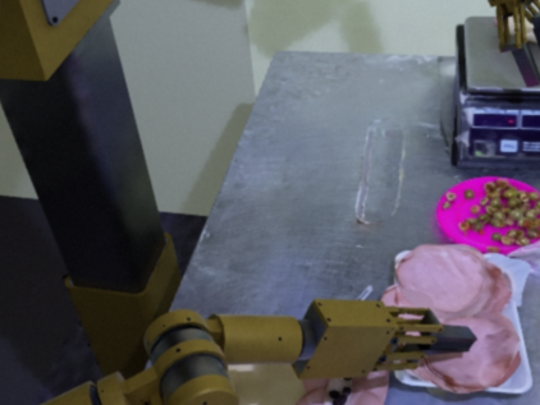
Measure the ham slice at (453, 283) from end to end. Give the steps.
Physical size ≈ 11.2 cm
Edge pixels: (412, 255), (477, 299)
Size in the image = √((477 - 412)² + (299 - 255)²) = 78 px
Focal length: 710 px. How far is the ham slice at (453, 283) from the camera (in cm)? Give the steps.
Distance = focal length × physical size / size in the image = 710 × 11.2 / 78 = 101.9 cm
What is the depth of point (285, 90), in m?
1.450
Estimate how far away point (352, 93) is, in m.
1.417
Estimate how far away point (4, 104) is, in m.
1.011
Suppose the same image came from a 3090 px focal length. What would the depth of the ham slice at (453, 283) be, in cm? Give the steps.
Distance = focal length × physical size / size in the image = 3090 × 11.2 / 78 = 443.7 cm
